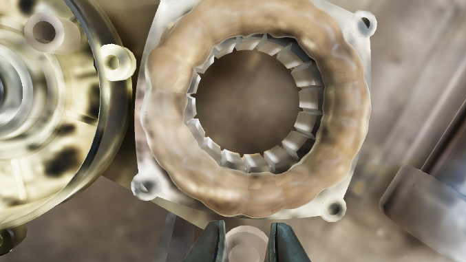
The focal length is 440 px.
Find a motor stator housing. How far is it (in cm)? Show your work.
Pixel: (315, 175)
Endpoints: (136, 88), (370, 114)
Span in the image = sqrt((370 - 136)^2 + (114 - 88)^2) = 235 px
Real span ≈ 7.6 cm
Distance = focal length * real span / span in the image = 440 * 7.6 / 235 = 14.2 cm
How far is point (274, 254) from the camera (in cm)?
8.2
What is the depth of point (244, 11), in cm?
13.2
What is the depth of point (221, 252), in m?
0.08
